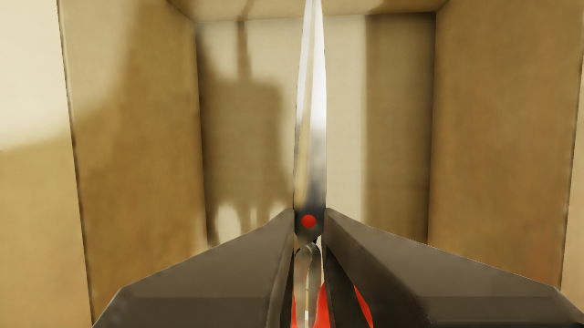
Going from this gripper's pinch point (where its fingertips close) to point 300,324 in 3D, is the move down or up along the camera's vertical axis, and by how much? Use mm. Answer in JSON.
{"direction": "down", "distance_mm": 38}

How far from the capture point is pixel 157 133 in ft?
0.463

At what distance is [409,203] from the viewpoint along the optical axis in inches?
7.41

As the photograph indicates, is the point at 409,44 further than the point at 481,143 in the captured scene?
Yes

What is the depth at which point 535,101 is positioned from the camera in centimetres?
9.5

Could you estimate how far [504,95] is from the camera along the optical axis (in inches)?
4.37

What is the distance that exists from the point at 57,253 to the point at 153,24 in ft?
0.336

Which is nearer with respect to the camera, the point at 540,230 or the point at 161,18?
the point at 540,230

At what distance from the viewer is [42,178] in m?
0.087

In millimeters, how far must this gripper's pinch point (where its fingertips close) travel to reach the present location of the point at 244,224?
97

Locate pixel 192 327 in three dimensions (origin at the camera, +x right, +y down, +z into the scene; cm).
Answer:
(-1.0, 1.6, 3.1)

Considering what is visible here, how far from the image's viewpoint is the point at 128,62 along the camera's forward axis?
12.0 centimetres

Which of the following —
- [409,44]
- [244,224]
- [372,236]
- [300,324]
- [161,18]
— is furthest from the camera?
[244,224]

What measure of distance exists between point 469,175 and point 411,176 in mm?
50

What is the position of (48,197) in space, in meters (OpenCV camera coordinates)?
(-0.070, 0.010, 0.089)

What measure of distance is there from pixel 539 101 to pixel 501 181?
3.3 centimetres

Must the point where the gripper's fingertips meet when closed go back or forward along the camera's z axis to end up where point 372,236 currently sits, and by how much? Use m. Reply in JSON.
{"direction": "back", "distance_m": 0.048}

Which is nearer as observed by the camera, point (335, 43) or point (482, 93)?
point (482, 93)

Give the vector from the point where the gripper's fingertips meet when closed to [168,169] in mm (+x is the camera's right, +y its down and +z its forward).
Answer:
(-67, -19, 40)

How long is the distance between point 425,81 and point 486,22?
0.057 metres

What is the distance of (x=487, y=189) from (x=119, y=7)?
159 millimetres

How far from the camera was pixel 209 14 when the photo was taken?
171 mm

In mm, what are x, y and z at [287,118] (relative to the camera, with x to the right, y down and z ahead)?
(-3, -28, 188)

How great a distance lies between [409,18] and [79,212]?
0.184 m

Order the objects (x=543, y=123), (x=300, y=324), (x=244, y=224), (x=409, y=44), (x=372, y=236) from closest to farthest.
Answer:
(x=372, y=236), (x=543, y=123), (x=300, y=324), (x=409, y=44), (x=244, y=224)

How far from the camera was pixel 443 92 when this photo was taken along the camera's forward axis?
164 millimetres

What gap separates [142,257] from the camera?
0.129 meters
